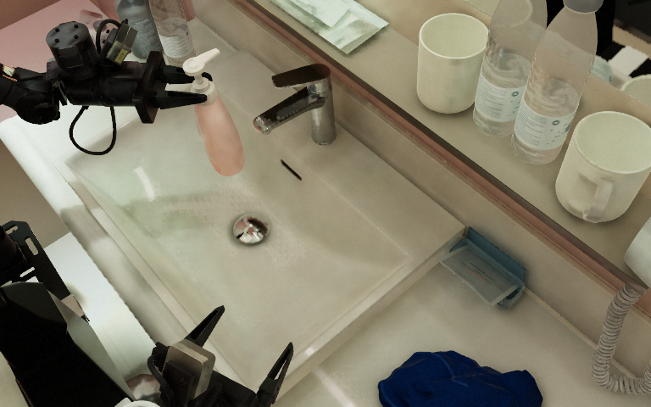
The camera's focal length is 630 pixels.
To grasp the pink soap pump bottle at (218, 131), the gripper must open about 6 centimeters.
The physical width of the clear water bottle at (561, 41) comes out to 6 centimeters.
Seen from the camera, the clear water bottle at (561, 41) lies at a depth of 59 centimeters.
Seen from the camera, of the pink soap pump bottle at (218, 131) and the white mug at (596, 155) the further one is the pink soap pump bottle.
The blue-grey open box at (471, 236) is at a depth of 99 centimeters.
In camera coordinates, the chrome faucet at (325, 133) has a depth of 108 centimeters.
